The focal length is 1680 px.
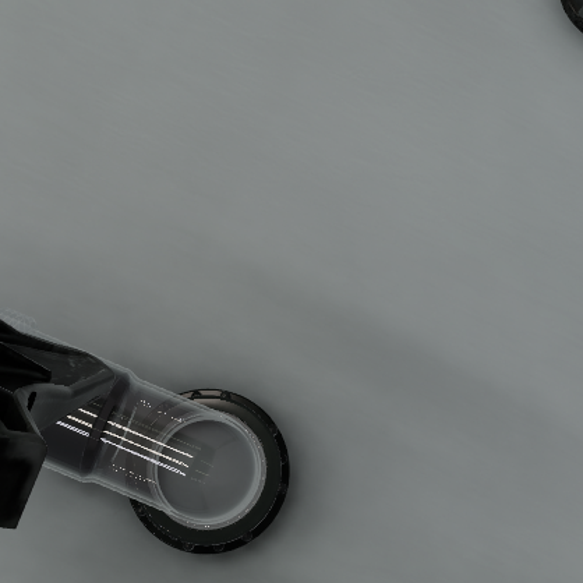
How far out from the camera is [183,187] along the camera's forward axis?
72.5cm

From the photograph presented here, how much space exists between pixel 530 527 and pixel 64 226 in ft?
0.77

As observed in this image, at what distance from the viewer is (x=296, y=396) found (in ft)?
2.35

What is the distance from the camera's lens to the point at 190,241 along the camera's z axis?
72.2cm

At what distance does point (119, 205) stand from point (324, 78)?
10.5 centimetres

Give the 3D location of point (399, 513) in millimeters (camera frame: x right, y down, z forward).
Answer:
(46, 94, 712)

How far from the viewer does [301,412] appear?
715mm

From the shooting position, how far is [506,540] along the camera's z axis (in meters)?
0.71

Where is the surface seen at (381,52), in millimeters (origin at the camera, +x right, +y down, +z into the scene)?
(40, -105, 737)

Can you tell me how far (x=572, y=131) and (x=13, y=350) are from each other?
36.6 cm

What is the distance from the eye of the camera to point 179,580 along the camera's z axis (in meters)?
0.70

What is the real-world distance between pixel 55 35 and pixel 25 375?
31.6 cm

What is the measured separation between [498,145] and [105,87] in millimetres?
173

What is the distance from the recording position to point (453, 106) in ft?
2.41

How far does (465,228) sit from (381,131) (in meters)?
0.06

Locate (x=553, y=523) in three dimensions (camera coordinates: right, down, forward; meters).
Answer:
(0.111, 0.099, 0.715)

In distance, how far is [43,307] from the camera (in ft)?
2.34

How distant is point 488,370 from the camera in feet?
2.37
